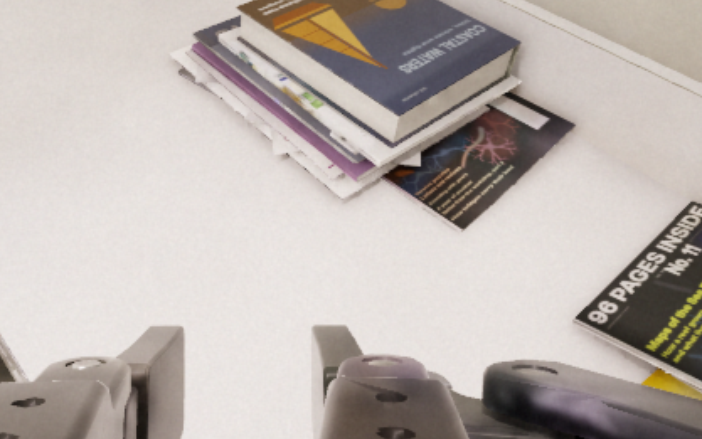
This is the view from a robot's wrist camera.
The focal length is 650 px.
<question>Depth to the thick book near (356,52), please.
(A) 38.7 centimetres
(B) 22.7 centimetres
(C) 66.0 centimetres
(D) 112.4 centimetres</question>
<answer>(C) 66.0 centimetres</answer>
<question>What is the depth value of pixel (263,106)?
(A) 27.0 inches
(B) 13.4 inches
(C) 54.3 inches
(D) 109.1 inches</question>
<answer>(A) 27.0 inches</answer>
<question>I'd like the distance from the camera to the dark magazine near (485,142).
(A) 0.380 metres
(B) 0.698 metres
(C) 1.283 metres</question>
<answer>(B) 0.698 metres</answer>
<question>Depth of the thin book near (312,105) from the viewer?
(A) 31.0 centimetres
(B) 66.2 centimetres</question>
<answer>(B) 66.2 centimetres</answer>
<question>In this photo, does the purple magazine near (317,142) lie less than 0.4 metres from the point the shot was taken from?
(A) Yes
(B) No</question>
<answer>(B) No</answer>
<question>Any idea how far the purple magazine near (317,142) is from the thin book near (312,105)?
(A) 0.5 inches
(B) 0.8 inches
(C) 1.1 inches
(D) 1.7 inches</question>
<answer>(D) 1.7 inches</answer>
